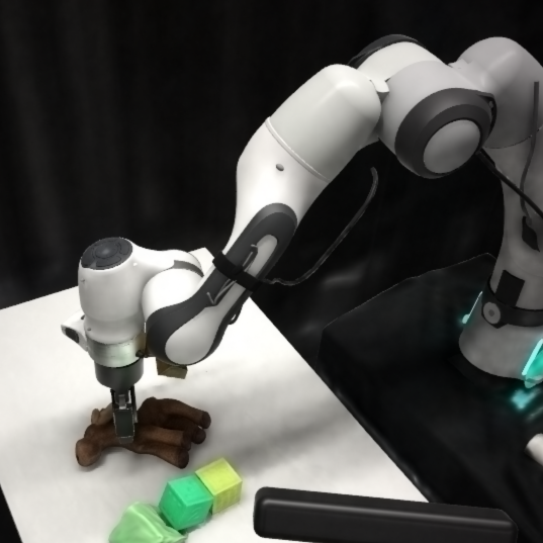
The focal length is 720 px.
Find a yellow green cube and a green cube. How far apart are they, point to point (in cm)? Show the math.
Yellow green cube: at (225, 486), depth ≈ 111.3 cm
Green cube: at (188, 492), depth ≈ 109.4 cm
Difference across the image ≈ 5.8 cm
Depth difference = 111.3 - 109.4 = 1.9 cm
Total distance = √(difference across the image² + depth difference²) = √(5.8² + 1.9²) = 6.1 cm
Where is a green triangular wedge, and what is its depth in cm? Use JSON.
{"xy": [142, 527], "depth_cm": 106.6}
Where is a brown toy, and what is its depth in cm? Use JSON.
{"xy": [160, 424], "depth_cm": 124.2}
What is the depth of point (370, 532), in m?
0.48
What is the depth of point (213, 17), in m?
1.49
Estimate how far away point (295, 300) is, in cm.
224.3
